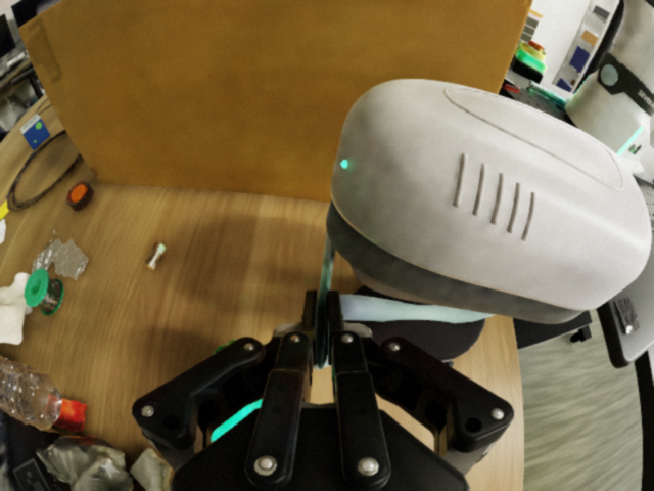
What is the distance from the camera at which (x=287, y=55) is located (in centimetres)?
17.4

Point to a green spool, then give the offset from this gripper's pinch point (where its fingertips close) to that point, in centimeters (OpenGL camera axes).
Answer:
(44, 286), offset (-31.3, -1.3, -4.7)

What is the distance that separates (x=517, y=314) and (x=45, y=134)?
2.678 feet

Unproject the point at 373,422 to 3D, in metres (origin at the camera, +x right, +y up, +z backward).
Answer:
(0.013, -0.049, -0.068)

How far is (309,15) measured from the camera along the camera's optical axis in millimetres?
147

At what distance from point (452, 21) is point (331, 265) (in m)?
0.183

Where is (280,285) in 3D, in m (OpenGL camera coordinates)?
(-0.044, -0.038, -0.267)

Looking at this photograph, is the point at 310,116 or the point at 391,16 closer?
the point at 391,16

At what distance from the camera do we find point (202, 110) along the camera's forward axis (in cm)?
21.7

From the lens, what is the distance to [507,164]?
6.4cm

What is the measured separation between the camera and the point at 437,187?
0.224 feet

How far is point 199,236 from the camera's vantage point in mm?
288

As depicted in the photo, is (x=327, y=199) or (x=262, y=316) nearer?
(x=262, y=316)

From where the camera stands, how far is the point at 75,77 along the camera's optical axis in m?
0.165

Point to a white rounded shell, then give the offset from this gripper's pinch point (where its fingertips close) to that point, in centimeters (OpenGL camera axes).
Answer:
(516,183), offset (5.3, 4.9, 9.3)

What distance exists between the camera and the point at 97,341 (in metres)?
0.215

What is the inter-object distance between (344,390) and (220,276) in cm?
21.8

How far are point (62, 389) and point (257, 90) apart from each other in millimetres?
356

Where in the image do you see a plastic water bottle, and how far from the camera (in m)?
(38,386), 0.138 m

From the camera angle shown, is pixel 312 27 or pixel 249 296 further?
pixel 249 296

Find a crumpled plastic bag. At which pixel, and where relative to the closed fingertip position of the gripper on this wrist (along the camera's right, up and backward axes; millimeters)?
[105, 460], offset (-184, -148, 19)
